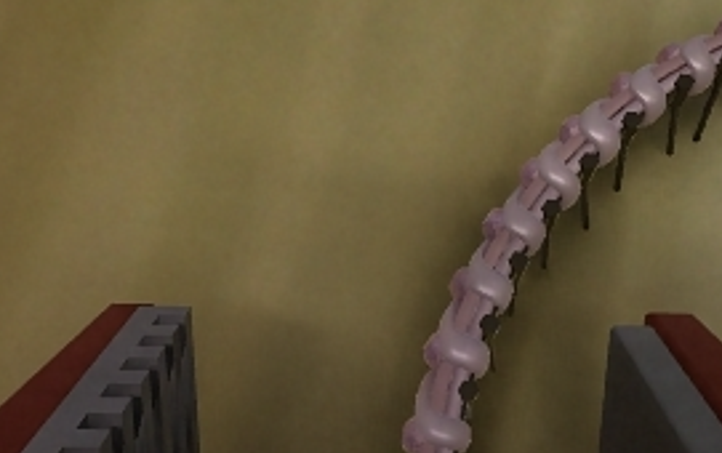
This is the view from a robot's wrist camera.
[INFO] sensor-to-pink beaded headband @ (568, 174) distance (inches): 3.6
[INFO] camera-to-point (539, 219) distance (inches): 3.5
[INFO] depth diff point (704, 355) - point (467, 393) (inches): -0.9
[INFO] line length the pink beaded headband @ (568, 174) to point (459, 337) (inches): 0.8
